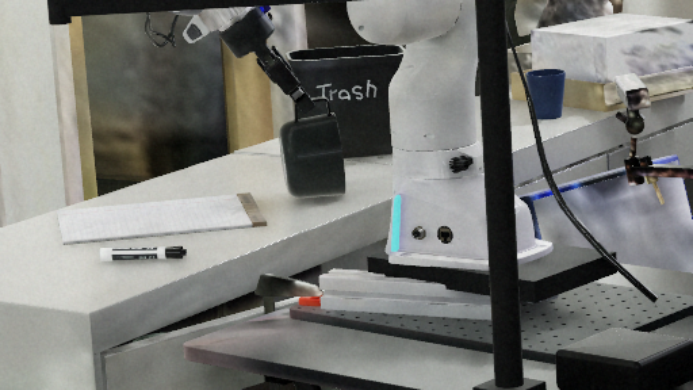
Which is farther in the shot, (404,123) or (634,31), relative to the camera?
(634,31)

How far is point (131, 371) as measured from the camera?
3.352 m

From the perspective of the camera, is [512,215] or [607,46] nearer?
[512,215]

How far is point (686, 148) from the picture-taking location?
4634 mm

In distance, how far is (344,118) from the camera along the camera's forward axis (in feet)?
13.575

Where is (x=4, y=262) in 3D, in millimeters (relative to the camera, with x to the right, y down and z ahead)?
(-483, 95, 3596)

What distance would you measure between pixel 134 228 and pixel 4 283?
314 mm

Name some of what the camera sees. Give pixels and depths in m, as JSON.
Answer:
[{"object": "black-and-white marker", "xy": [115, 255], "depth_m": 3.550}, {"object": "white notepad", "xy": [187, 210], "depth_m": 3.827}, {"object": "black cup", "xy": [310, 161], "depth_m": 3.826}]

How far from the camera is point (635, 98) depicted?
3606mm

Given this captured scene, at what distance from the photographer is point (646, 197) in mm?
4247

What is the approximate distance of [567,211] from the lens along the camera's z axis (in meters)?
3.255

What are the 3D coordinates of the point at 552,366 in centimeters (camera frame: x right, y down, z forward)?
(24.7, 20.4, 304.1)

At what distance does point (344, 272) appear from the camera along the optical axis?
3321 mm

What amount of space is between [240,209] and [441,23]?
69.7 cm

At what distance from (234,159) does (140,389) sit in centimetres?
91.8

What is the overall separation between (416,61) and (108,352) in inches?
21.77

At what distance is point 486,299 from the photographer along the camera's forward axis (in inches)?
126.74

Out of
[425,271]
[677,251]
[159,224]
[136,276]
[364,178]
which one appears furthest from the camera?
[677,251]
